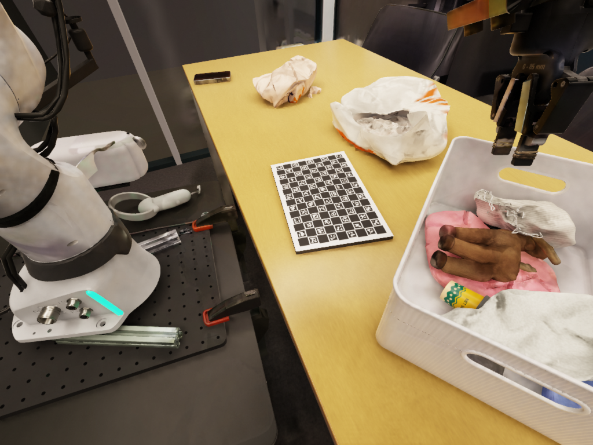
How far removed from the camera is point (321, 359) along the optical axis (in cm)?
39.7

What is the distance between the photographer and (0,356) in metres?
0.436

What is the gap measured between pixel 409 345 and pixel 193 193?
593 millimetres

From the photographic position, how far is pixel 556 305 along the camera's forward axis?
0.382 m

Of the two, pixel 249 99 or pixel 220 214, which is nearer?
pixel 220 214

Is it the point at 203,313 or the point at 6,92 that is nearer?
the point at 6,92

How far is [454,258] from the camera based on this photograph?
17.26 inches

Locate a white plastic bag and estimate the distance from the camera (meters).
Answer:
(371, 121), 0.808 meters

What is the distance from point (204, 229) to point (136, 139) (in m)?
0.223

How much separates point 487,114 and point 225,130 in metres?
0.850

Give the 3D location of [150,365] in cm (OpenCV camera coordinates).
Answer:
(-22.9, 22.5, 43.0)

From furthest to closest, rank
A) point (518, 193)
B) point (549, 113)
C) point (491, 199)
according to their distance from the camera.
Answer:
1. point (518, 193)
2. point (491, 199)
3. point (549, 113)

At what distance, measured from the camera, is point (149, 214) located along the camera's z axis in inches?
25.35

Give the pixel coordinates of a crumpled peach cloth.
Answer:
(282, 90)

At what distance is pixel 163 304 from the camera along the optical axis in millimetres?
500

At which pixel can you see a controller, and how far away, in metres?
(152, 203), 0.656 metres

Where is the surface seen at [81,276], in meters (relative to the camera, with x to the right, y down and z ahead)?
(-0.299, 0.075, 0.381)

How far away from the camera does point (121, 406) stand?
1.323ft

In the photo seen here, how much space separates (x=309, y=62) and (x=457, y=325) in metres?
1.029

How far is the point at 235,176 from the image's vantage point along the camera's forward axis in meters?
0.709
